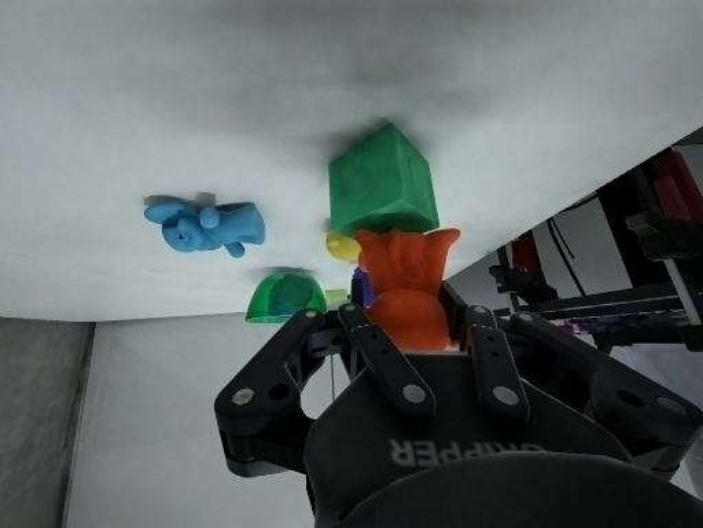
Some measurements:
Along the camera's viewing axis, the green block located at x=383, y=165 is 5.8 inches out.
Measured from the camera, the light blue toy located at x=214, y=228 is 8.8 inches away.
From the look of it, point x=628, y=186 is 15.0 inches from the camera.
The depth of point x=195, y=404 is 34.3 inches.
